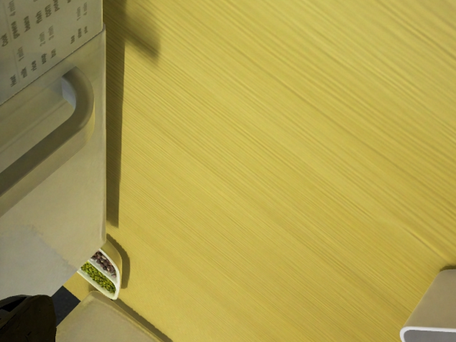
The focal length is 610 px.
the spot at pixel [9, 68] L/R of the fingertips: Left
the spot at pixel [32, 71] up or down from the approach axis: Down
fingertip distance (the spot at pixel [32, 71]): 255 millimeters
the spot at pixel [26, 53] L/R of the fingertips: Left
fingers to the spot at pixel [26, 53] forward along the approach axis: 202 millimeters
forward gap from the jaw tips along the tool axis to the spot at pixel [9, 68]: 195 millimeters
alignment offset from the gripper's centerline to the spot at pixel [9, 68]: Left 143 millimeters, then down 14 millimeters
